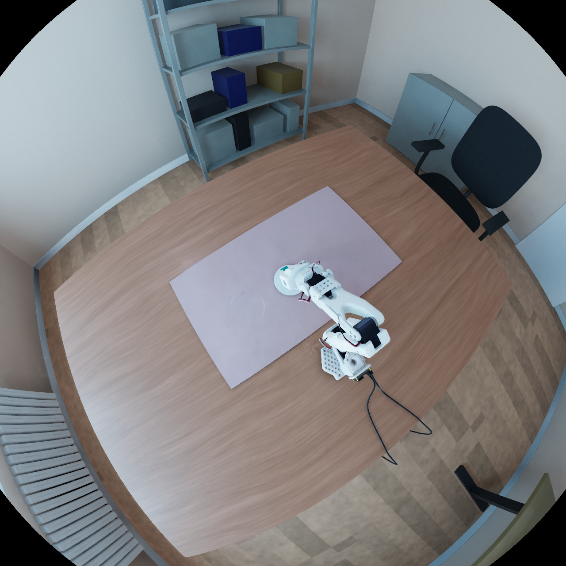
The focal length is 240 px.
<question>What is the depth value of the pink rectangular sheet near x=240, y=341?</question>
<answer>approx. 59.5 centimetres</answer>
<question>How far is the spot at x=398, y=288 away from the pink rectangular sheet near x=240, y=341?</question>
<answer>approx. 46.9 centimetres</answer>
<question>What's the z-distance of the spot at x=204, y=86 from the camera?</question>
<answer>approx. 138.5 centimetres</answer>
